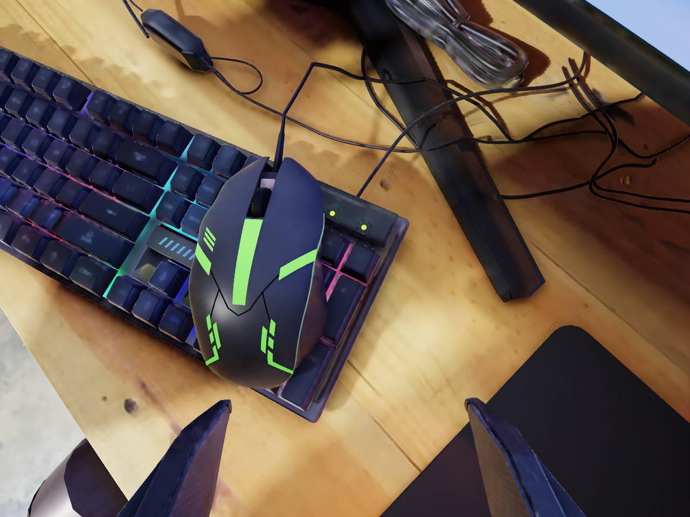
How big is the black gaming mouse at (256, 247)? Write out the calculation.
Real span ≈ 11.7 cm
Opposite edges: (253, 162), (261, 388)
Span in pixels = √((261 - 253)² + (388 - 162)²) = 226 px
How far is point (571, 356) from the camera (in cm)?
20.6
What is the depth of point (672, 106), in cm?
13.7
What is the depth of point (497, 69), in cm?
23.4
